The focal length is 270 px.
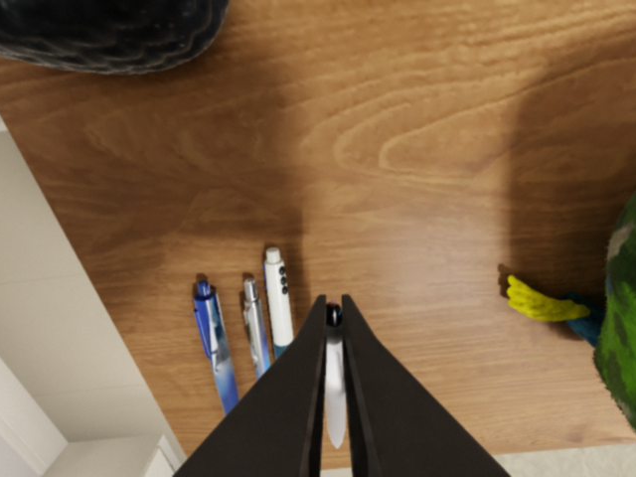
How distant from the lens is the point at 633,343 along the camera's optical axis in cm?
10.0

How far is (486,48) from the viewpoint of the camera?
10.6cm

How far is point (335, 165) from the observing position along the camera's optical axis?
0.416 feet

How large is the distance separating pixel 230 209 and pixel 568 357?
0.23 m

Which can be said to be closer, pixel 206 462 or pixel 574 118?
pixel 206 462

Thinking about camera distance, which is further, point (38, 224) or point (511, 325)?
point (38, 224)

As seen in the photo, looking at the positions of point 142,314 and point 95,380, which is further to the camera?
point 95,380

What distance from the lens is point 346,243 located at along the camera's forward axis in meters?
0.14

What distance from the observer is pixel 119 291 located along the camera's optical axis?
0.520 feet

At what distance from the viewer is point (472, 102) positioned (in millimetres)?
114

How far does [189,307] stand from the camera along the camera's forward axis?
0.530 ft

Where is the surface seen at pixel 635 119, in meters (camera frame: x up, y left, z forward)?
(0.054, -0.145, 0.114)

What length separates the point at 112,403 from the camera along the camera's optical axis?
4.647 feet

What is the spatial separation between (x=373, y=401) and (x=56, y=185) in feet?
0.56

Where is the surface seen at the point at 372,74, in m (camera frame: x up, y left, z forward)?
(0.070, -0.024, 0.112)

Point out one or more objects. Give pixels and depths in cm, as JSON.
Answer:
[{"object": "blue silver pen", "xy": [251, 310], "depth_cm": 15.1}]

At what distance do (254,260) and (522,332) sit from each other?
0.17 metres

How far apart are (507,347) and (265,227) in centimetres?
17.1
